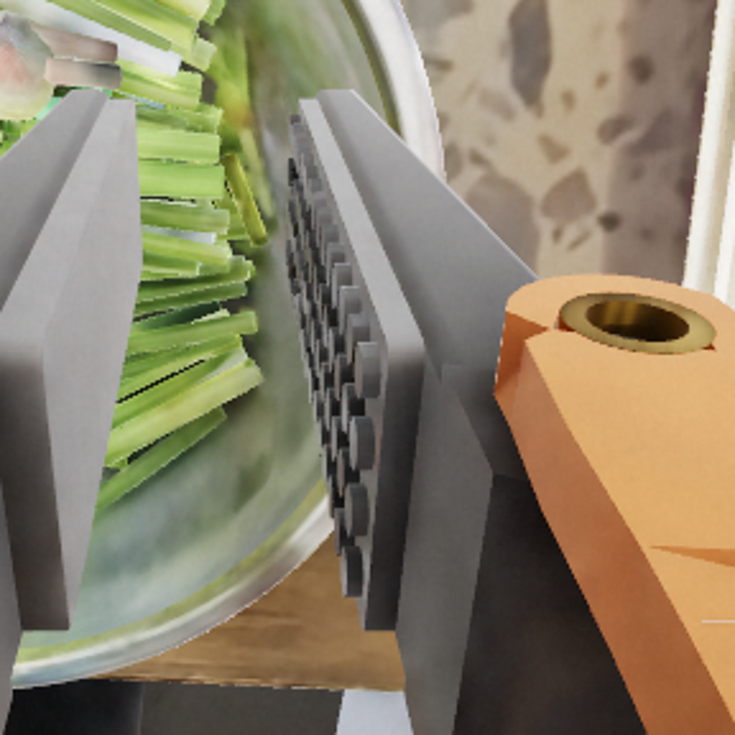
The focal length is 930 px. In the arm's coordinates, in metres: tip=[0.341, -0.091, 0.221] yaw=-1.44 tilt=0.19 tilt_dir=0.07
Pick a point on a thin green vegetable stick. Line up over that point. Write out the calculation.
Thin green vegetable stick: at (162, 141)
Going straight down, the gripper lands at: (209, 134)
Error right in the image: about -0.011 m
Error up in the image: about -0.002 m
Image right, in the arm's axes = (cos(yaw), sin(yaw)) = (cos(-1.44), sin(-1.44)) = (0.130, -0.991)
Image up, in the arm's axes = (-sin(yaw), cos(yaw)) = (0.991, 0.130)
Move = error right * image right + error up * image up = -0.011 * (0.130, -0.991) + (-0.002) * (0.991, 0.130) = (-0.003, 0.011) m
Goal = tip + move = (0.341, -0.091) + (-0.003, 0.011) = (0.338, -0.080) m
Distance to move = sqrt((-0.003)^2 + 0.011^2) = 0.011 m
Lined up before moving (within 0.02 m)? 0.011 < 0.02, so yes
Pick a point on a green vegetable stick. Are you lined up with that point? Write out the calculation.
Green vegetable stick: at (169, 182)
Going straight down, the gripper lands at: (209, 134)
Error right in the image: about -0.010 m
Error up in the image: about -0.012 m
Image right, in the arm's axes = (cos(yaw), sin(yaw)) = (cos(-1.44), sin(-1.44)) = (0.130, -0.991)
Image up, in the arm's axes = (-sin(yaw), cos(yaw)) = (0.991, 0.130)
Move = error right * image right + error up * image up = -0.010 * (0.130, -0.991) + (-0.012) * (0.991, 0.130) = (-0.013, 0.008) m
Goal = tip + move = (0.341, -0.091) + (-0.013, 0.008) = (0.328, -0.083) m
Distance to move = sqrt((-0.013)^2 + 0.008^2) = 0.015 m
Lined up (within 0.02 m)? 0.015 < 0.02, so yes
